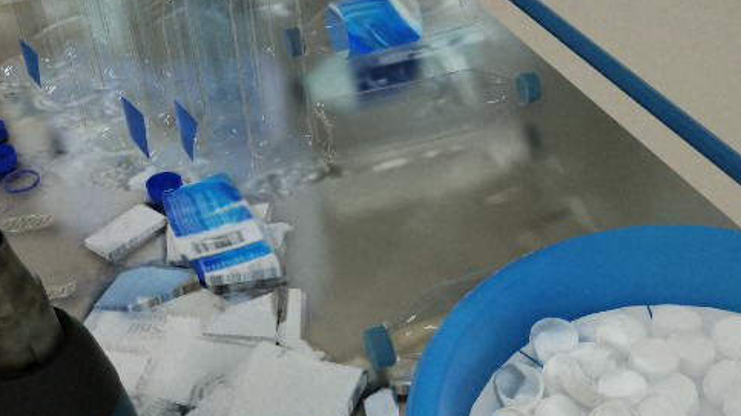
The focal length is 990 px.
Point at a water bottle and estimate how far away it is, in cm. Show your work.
Position in the image: (187, 34)
Endpoints: (170, 69), (240, 59)
Size in pixels = sqrt((240 - 170)^2 + (69 - 59)^2) = 71 px
Real size ≈ 5.4 cm
Distance from the camera = focal length * real size / size in pixels = 990 * 5.4 / 71 = 75.3 cm
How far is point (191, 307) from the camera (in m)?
0.719
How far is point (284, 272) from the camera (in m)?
0.748
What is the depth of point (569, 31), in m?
1.617
